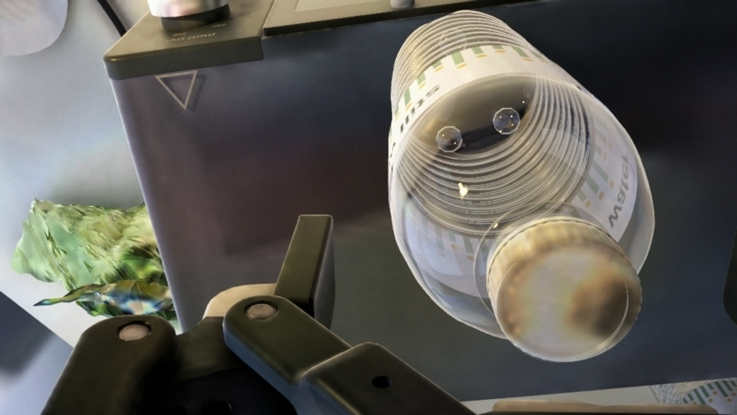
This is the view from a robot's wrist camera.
(1) What lateral and vertical jog brings the TCP onto the line toward the spot at column 374, row 46? Use cm. Round it. Reply in plain English.
Solution: The offset is 4 centimetres to the left and 1 centimetre up.
(2) Does the TCP fall short of the spot at column 272, row 102 after 30 centimetres along its heading?
Solution: no
(3) The spot at column 260, row 166 is on the left or the right of the end effector? Reply in plain English.
Solution: My answer: left.
(4) How far ahead along the tool axis is the spot at column 260, row 166 from the TCP? Use cm. Round it. Reply in plain English.
Solution: Something like 16 centimetres.
(5) For the spot at column 272, row 102, what's the left/right correction for the gripper? Use cm. Round it. Reply in plain English.
Solution: Should be 9 centimetres to the left.
(6) 40 centimetres forward along the gripper axis — would that still leave it short of the spot at column 374, row 46?
Solution: no
